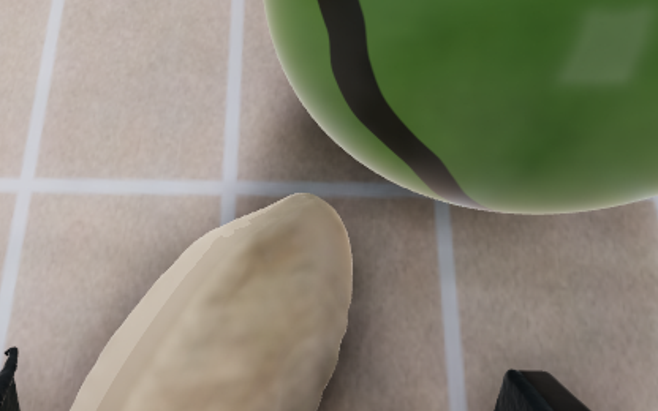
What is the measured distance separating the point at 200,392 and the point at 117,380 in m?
0.012

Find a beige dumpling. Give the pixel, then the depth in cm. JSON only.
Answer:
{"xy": [268, 365], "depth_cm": 8.8}

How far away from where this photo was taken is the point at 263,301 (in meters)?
0.085

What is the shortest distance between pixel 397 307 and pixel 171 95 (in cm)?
5.9

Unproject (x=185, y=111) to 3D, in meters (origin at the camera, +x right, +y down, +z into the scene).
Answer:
(-0.028, -0.019, 0.115)

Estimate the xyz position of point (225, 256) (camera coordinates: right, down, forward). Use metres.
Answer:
(-0.014, 0.007, 0.081)

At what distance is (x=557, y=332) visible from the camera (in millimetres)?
108

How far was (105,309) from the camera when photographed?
103 millimetres

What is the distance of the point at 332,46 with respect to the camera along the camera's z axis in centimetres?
6.8

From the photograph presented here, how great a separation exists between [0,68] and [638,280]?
12.6cm

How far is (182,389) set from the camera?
78mm

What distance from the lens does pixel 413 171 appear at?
0.255 feet

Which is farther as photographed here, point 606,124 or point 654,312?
point 654,312

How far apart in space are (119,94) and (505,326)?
0.272 ft

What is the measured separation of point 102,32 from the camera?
0.389 ft

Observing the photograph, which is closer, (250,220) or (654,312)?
(250,220)

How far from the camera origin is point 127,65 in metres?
0.117
